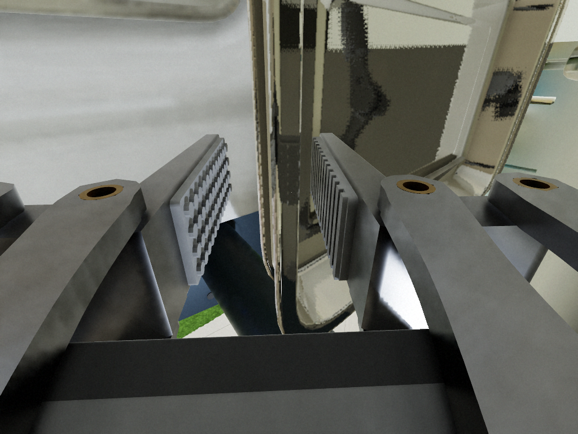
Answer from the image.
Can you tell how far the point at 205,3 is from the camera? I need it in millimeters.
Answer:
The depth is 228mm.
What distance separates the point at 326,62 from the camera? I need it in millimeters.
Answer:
Depth: 119mm.
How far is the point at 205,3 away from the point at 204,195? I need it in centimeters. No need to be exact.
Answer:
My estimate is 24cm.
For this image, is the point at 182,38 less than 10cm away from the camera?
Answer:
No
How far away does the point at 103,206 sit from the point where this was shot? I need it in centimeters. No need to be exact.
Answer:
Approximately 4cm.
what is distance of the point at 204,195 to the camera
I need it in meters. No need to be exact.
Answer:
It's 0.07m away.
